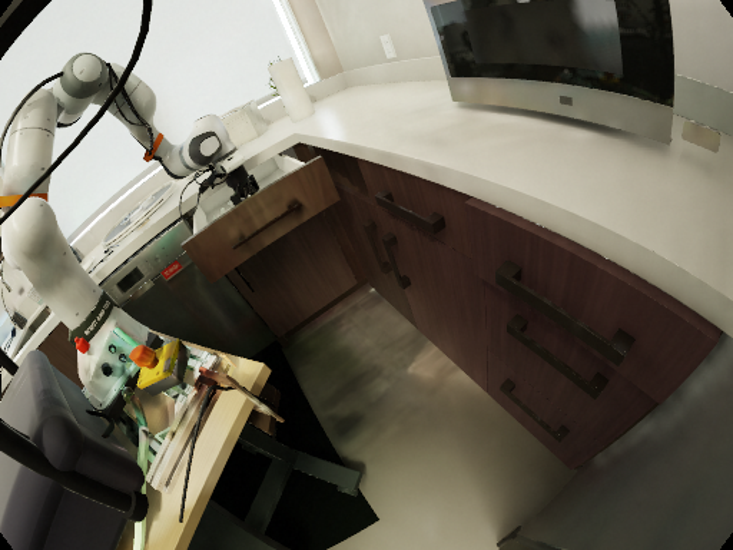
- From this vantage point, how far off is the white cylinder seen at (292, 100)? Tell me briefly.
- Looks like 1109 mm.
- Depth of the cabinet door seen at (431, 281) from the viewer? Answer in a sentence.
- The depth is 796 mm.
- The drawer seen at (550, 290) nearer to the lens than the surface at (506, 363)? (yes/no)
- yes
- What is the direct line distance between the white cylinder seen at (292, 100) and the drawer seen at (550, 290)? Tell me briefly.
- Around 1182 mm, point to point.
